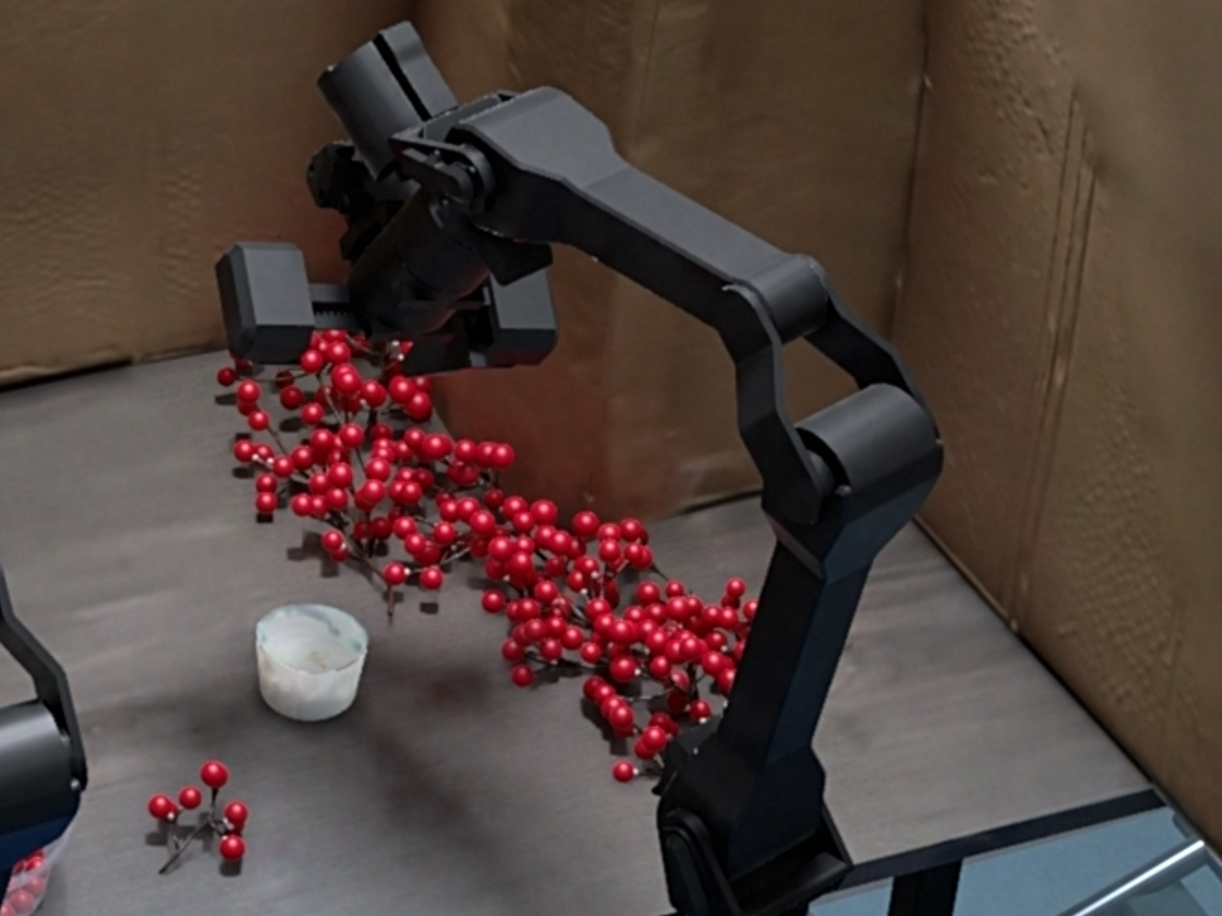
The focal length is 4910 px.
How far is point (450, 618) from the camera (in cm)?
284.3
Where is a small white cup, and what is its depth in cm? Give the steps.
Pixel: (317, 677)
Edge pixels: (312, 604), (312, 720)
Size in the image = 720 − 604 = 116 px
Physical size ≈ 6.9 cm
Depth = focal length × physical size ÷ size in the image = 4910 × 6.9 ÷ 116 = 292.1 cm
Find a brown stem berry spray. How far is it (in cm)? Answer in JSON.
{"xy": [235, 810], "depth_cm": 265.8}
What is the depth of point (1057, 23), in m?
2.64
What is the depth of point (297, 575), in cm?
286.5
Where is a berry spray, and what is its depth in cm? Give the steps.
Pixel: (375, 393)
Edge pixels: (301, 416), (334, 343)
Size in the image = √((334 − 301)² + (416 − 343)²) = 80 px
Physical size ≈ 5.1 cm
Depth = focal length × physical size ÷ size in the image = 4910 × 5.1 ÷ 80 = 313.0 cm
